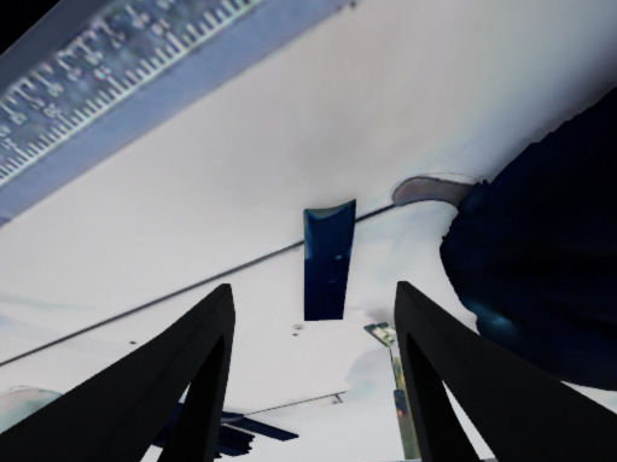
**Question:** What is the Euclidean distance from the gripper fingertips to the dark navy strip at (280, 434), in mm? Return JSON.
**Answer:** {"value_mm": 342}

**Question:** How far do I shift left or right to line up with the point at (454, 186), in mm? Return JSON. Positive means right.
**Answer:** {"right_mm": 59}

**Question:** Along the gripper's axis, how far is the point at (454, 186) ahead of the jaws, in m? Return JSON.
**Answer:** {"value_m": 0.053}

